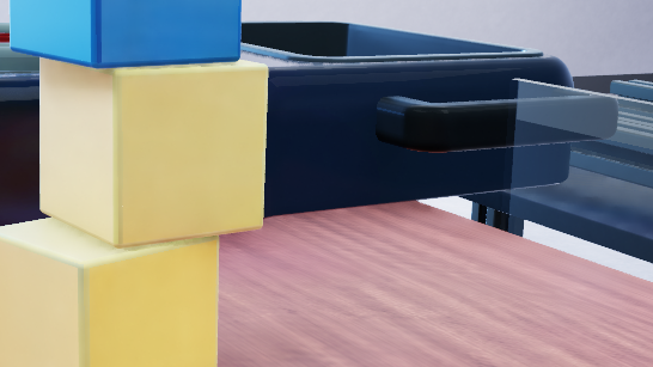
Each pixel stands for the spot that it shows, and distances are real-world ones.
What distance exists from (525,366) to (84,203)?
91 millimetres

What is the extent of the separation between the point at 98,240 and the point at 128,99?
26 millimetres

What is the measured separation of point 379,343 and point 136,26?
88 millimetres

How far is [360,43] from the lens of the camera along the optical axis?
1.656 feet

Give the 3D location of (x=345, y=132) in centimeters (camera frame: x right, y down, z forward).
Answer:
(0.6, -1.5, 35.1)

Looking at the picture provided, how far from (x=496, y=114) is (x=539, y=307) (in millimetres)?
96

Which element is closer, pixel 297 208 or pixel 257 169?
pixel 257 169

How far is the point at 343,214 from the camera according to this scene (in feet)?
1.15

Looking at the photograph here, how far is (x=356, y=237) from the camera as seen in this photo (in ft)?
1.06

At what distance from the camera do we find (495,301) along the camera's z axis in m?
0.27

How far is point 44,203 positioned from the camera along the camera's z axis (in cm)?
21.2

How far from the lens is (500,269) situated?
29.7cm

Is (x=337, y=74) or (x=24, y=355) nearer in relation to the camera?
(x=24, y=355)

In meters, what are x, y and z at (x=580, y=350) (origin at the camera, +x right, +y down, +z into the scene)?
(0.052, 0.034, 0.239)

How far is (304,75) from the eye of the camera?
13.56 inches

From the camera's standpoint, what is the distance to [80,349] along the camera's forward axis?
188 millimetres

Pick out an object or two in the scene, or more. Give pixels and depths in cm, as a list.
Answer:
- yellow block [150, 140]: 19.1 cm
- yellow cube [72, 329]: 18.8 cm

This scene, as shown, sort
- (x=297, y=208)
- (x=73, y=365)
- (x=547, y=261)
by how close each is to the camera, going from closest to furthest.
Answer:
(x=73, y=365) < (x=547, y=261) < (x=297, y=208)
